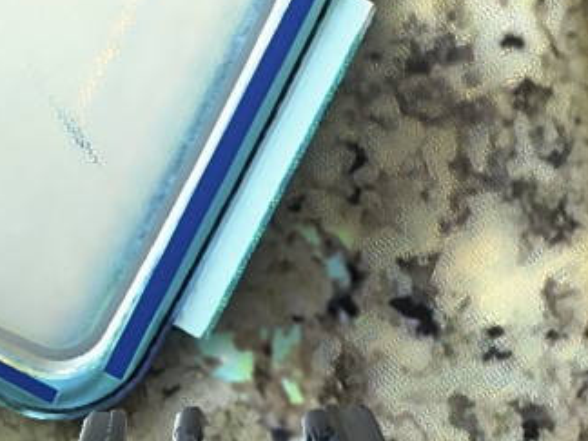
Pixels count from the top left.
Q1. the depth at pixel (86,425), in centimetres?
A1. roughly 18.9 centimetres

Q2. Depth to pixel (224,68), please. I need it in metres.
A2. roughly 0.344 metres

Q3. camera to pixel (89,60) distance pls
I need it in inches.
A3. roughly 13.5 inches

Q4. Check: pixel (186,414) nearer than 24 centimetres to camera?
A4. yes

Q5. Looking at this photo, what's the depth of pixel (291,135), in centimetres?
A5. roughly 32.8 centimetres

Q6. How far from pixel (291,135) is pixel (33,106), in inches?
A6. roughly 2.7 inches

